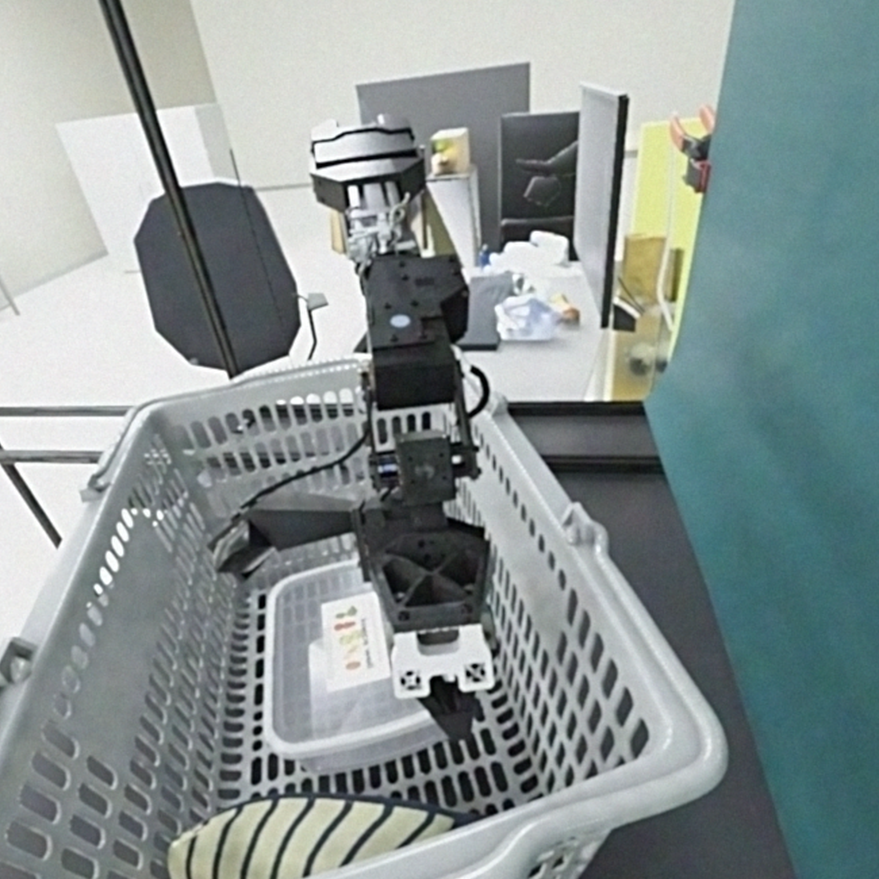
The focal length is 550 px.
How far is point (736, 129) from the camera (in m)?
0.578
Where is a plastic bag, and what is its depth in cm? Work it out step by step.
Position in the image: (514, 322)
Edges: (497, 317), (563, 317)
Span in pixels = 563 - 497 = 66 px
Actual span ≈ 14.0 cm
Distance from the camera = focal length * actual span / span in pixels = 550 * 14.0 / 66 = 116.7 cm
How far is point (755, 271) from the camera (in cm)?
52.3
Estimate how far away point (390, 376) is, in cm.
29.2
